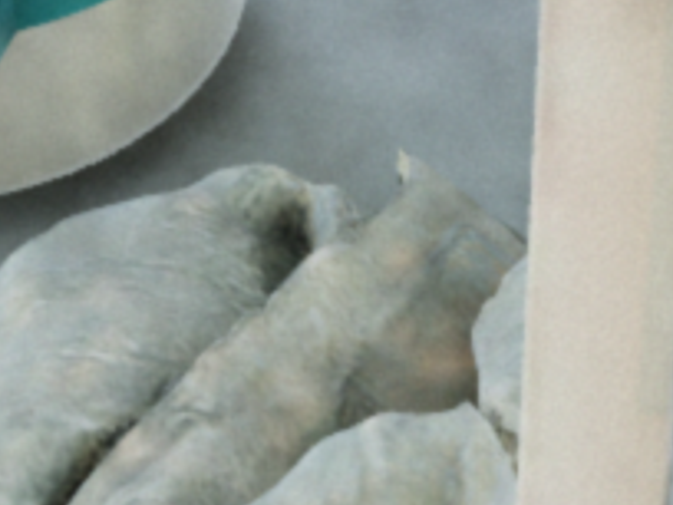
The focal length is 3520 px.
Question: Estimate how far pixel column 107, row 143 lies from pixel column 598, row 328 in the physical scene. Reply in plain English.
Answer: I'd say 16.1 inches.

Question: distance from camera to pixel column 229, row 341? Reply in plain English.
Answer: About 19.8 inches.

Question: Straight-line distance, pixel column 381, row 486 to pixel column 37, row 143? Reply in plain English.
Answer: It's about 6.3 inches.

